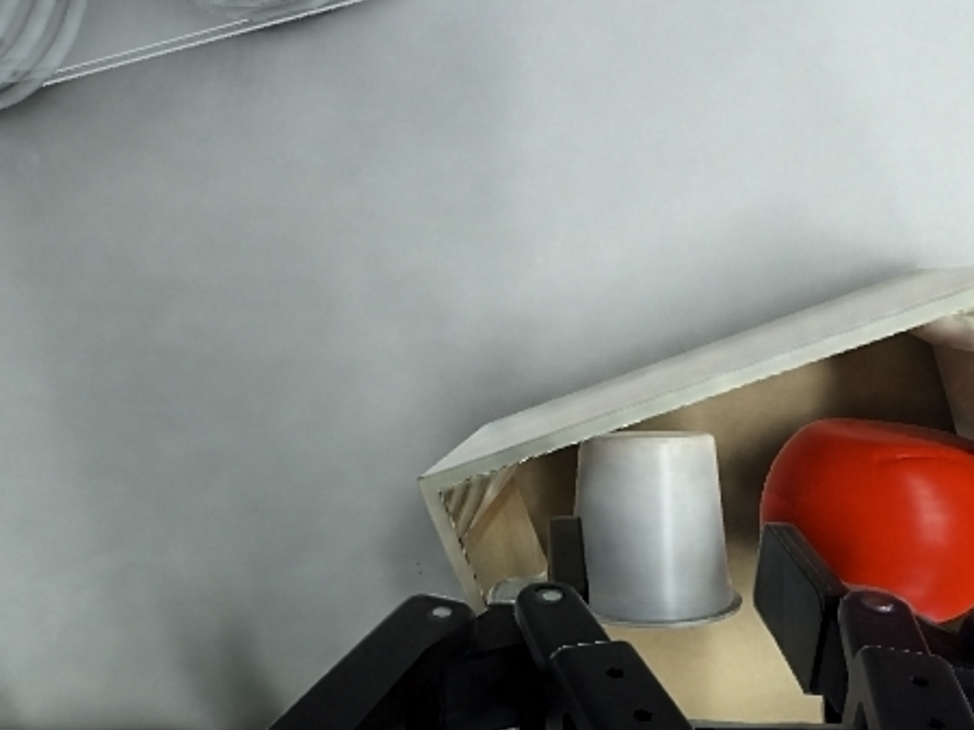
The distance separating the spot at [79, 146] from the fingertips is 21.5 centimetres.
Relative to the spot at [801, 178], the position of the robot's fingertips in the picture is lower.
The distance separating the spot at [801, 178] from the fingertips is 10.8 centimetres.
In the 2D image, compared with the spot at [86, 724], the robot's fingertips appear higher.
